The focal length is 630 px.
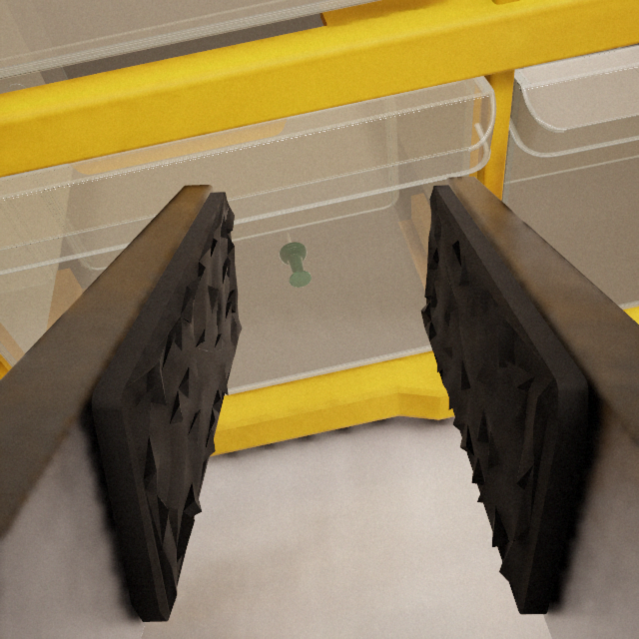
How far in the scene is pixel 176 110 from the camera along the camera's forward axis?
0.105 meters

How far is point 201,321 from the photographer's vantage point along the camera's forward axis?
66mm

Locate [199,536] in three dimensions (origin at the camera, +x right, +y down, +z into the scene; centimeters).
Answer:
(-3.4, 6.1, 17.5)

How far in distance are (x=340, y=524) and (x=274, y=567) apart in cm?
2.1

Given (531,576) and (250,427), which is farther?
(250,427)

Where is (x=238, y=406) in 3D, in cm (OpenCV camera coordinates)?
(-2.3, 2.4, 17.3)

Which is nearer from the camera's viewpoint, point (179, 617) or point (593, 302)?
point (593, 302)

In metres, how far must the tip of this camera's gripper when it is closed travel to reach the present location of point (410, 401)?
0.091

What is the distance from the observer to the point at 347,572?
0.534ft

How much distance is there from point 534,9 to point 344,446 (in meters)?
0.126

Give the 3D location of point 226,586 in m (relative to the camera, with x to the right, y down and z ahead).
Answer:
(-0.024, 0.070, 0.164)

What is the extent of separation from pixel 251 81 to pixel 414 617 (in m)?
0.128

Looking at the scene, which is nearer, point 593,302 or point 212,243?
point 593,302

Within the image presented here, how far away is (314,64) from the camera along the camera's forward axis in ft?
0.337

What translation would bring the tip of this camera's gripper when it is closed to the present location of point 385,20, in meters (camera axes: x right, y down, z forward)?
(0.009, -0.042, 0.014)

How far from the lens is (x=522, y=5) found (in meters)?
0.103

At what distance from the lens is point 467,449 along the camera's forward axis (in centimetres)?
6.5

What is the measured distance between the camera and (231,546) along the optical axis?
172mm

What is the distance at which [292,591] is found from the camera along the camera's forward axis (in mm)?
161

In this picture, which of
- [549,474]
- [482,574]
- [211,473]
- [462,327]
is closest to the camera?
[549,474]

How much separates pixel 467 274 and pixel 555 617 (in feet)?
0.107

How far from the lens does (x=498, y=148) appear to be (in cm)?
12.5

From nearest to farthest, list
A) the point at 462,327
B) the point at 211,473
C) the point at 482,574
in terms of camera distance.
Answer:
1. the point at 462,327
2. the point at 482,574
3. the point at 211,473

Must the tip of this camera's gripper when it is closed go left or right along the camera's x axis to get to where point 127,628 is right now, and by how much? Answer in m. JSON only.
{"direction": "left", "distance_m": 0.016}

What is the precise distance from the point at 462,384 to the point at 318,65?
63mm

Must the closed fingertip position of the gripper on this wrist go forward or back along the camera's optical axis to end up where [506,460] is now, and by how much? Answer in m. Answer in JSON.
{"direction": "back", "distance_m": 0.040}
